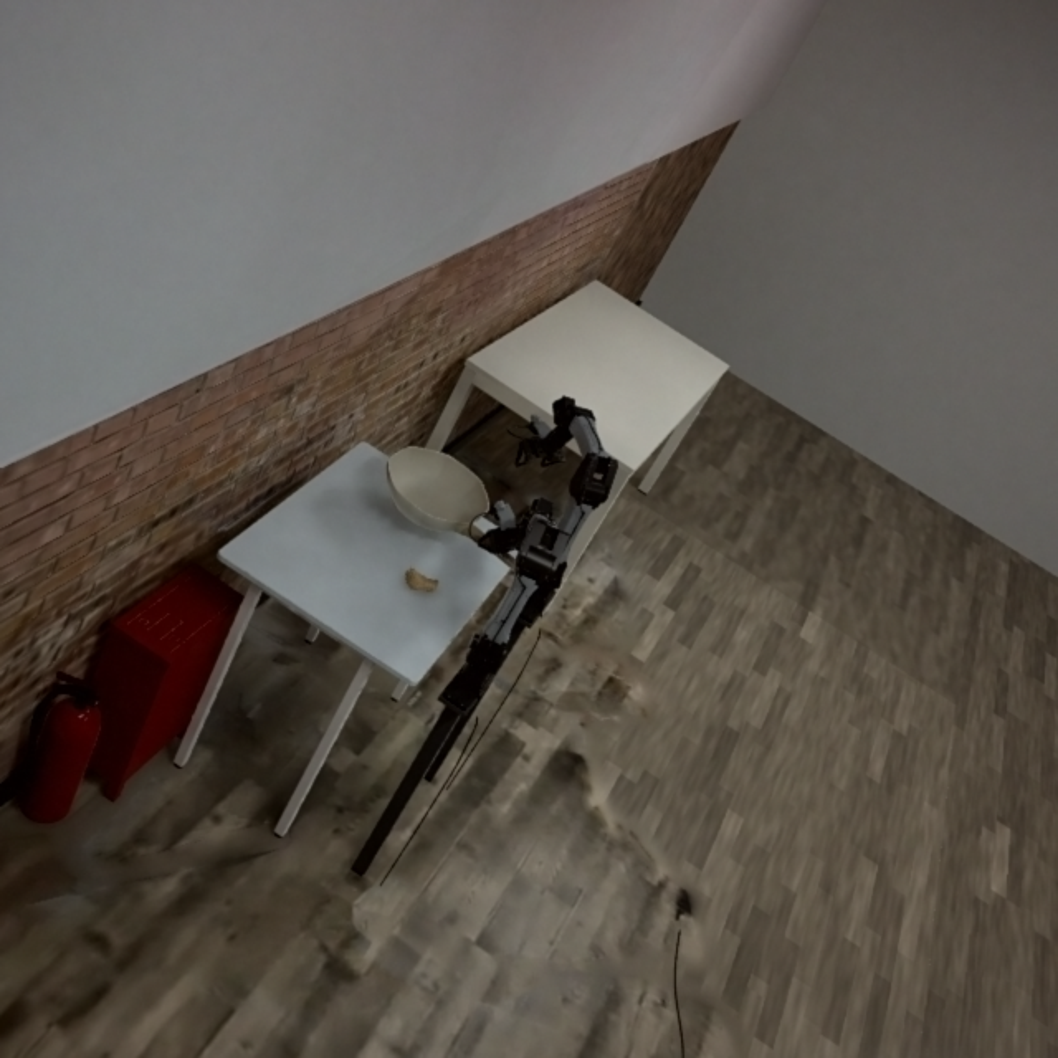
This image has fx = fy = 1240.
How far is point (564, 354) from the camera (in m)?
4.864
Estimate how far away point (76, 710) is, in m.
2.970
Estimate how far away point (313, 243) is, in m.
2.471
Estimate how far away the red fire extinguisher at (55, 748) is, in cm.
292.6
